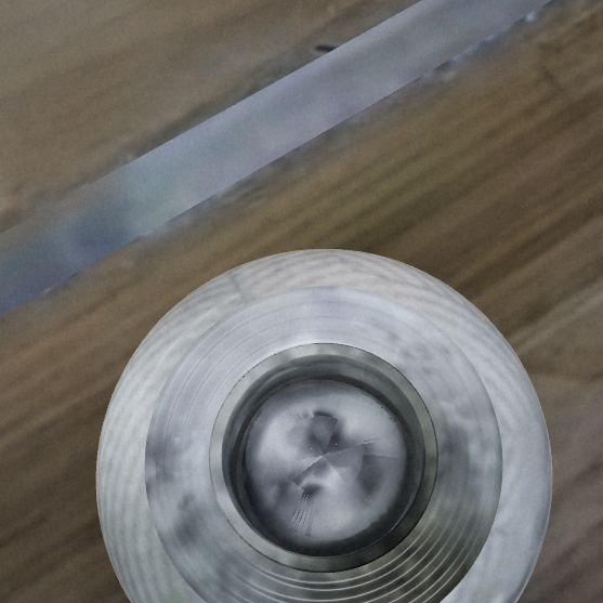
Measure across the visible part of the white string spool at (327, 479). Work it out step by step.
Actual size ~ 4.7 cm
Edges: (96, 479), (551, 479)
Size in pixels = 551 - 96 = 455 px
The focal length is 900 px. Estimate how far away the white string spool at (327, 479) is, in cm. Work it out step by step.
Depth = focal length * actual size / size in pixels = 900 * 4.7 / 455 = 9.3 cm
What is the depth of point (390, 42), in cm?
22.4
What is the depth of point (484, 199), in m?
0.212
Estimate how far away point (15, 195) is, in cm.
21.2
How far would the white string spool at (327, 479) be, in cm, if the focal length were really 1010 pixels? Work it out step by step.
Depth = focal length * actual size / size in pixels = 1010 * 4.7 / 455 = 10.4 cm
